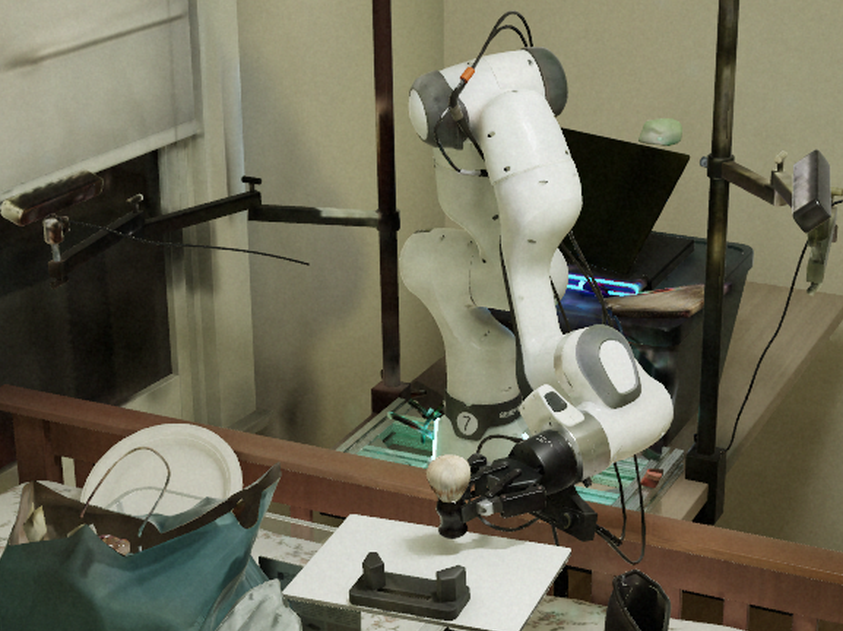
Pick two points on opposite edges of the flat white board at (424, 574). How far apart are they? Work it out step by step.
Real span ≈ 30.1 cm
Opposite edges: (313, 557), (546, 594)
Span in the image = √((546 - 313)² + (594 - 557)²) = 236 px
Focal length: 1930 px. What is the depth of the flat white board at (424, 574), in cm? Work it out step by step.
Distance = focal length × real span / span in the image = 1930 × 30.1 / 236 = 246.2 cm
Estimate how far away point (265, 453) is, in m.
2.951
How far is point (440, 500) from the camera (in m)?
2.348
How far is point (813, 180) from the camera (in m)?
2.264
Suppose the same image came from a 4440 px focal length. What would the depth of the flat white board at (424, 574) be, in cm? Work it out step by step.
Distance = focal length × real span / span in the image = 4440 × 30.1 / 236 = 566.3 cm
